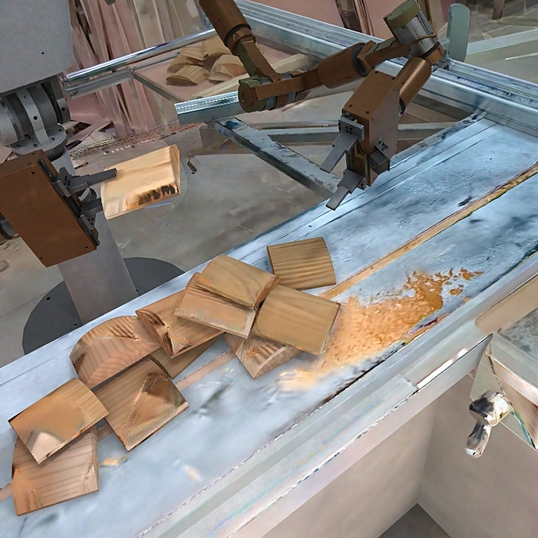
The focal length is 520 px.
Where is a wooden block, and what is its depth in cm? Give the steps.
Position in the image: (151, 181)
Endpoints: (100, 195), (179, 168)
Span in the image = √((179 − 100)² + (195 − 168)²) = 83 px
Real span ≈ 11.2 cm
Distance from the camera = focal length × real span / span in the image = 520 × 11.2 / 83 = 70.2 cm
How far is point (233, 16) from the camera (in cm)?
107.6
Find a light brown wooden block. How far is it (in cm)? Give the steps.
Position in the image: (304, 313)
Endpoints: (261, 306), (330, 329)
Span in the image = √((330 − 261)² + (329 − 306)²) = 73 px
Real span ≈ 10.8 cm
Distance from the camera = focal length × real span / span in the image = 520 × 10.8 / 73 = 76.9 cm
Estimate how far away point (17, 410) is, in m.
0.752
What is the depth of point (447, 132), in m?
1.230
